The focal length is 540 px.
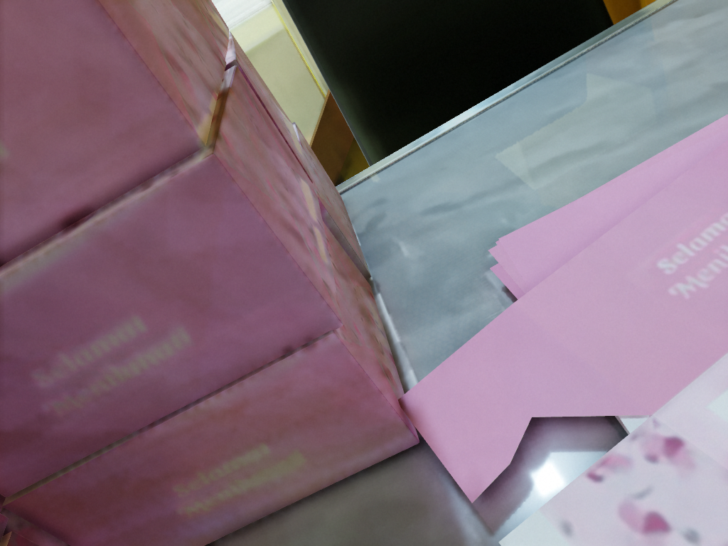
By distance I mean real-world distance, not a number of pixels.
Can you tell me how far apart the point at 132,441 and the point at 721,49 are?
0.38 metres

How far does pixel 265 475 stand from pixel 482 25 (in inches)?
21.05

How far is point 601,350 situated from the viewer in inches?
7.67

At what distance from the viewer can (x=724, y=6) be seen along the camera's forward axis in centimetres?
36.0

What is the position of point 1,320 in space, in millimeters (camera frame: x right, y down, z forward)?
(-107, 14, 158)

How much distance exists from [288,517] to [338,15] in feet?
1.69

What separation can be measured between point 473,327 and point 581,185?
107 mm

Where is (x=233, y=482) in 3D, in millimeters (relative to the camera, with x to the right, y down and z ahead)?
(-52, 83, 213)

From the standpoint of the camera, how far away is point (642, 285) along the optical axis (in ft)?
0.68

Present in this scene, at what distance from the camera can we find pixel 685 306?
0.19 meters

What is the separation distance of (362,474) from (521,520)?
0.225ft

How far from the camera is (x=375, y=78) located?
0.59 meters

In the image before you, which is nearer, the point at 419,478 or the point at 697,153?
the point at 419,478

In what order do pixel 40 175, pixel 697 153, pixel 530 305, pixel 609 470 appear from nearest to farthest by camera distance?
pixel 40 175
pixel 609 470
pixel 530 305
pixel 697 153

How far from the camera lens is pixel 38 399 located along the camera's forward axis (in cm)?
17.7

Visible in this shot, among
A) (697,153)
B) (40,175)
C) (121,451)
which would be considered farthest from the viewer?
(697,153)

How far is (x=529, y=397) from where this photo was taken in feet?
0.64

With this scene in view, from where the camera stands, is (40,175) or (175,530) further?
(175,530)

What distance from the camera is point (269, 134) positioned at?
0.765 ft

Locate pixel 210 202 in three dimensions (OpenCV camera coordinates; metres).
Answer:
(-0.043, -0.020, 0.149)

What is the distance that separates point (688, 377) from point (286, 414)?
0.454 feet

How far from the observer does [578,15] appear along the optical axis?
58.3 cm

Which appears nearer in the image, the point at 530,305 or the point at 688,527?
the point at 688,527
